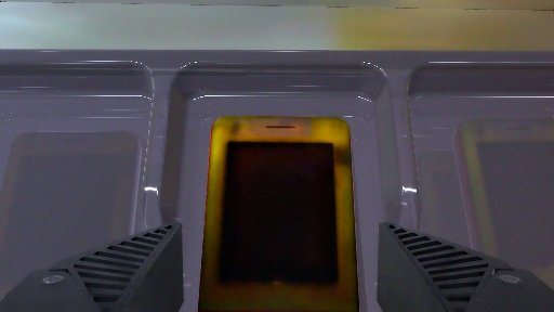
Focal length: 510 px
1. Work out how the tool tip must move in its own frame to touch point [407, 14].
8.0 cm right / 10.2 cm up / 15.8 cm forward
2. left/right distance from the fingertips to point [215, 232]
2.3 cm left
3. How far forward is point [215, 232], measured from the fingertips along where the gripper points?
~0.8 cm
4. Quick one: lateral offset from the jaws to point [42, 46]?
14.3 cm left
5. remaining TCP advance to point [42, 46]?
~14.5 cm
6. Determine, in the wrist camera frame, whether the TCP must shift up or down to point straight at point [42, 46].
up
